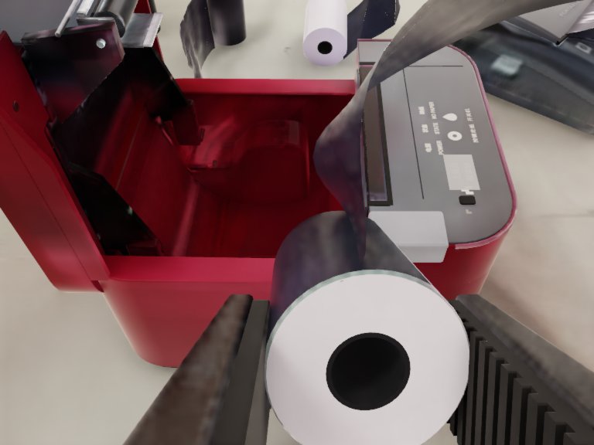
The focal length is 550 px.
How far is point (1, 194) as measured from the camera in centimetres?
16.5

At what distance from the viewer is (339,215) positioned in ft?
0.420

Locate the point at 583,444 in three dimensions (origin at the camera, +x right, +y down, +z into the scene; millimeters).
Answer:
(27, 21, 51)

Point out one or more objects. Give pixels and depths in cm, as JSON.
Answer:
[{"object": "paper roll", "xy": [340, 315], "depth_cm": 8.3}, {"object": "black hollow cylinder", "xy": [203, 22], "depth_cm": 40.0}]

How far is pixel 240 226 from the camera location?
0.291 meters

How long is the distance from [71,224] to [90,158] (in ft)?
0.145

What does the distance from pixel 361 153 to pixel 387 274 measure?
0.437 feet

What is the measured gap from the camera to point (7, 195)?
0.543 ft

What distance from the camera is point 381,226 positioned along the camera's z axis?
0.182 m

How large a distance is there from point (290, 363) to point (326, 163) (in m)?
0.046

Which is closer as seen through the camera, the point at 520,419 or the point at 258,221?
the point at 520,419

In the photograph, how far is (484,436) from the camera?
7.8 centimetres

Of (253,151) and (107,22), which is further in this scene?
(253,151)

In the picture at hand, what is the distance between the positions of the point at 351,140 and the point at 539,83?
12.15 inches

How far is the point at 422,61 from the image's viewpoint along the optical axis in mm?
242

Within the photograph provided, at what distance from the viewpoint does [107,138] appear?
22.8 centimetres

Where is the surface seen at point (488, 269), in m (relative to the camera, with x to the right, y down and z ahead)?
(0.068, 0.017, 0.198)

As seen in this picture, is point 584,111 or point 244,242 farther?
point 584,111
